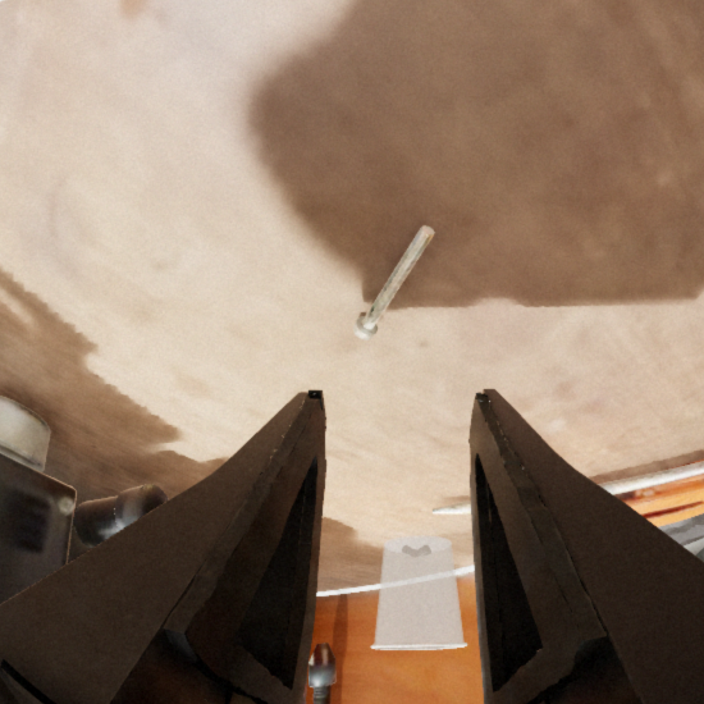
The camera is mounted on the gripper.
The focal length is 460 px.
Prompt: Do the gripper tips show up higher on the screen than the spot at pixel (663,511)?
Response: yes

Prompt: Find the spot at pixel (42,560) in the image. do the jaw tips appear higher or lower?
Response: higher

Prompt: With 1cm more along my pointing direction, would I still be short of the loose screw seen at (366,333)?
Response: yes

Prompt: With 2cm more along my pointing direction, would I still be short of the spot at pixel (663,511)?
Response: yes

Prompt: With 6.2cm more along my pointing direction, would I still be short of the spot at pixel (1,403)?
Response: no

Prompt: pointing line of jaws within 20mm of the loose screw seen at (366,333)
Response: yes

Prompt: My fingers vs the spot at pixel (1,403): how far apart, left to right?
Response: 6.9in left

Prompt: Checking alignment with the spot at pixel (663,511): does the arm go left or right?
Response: right

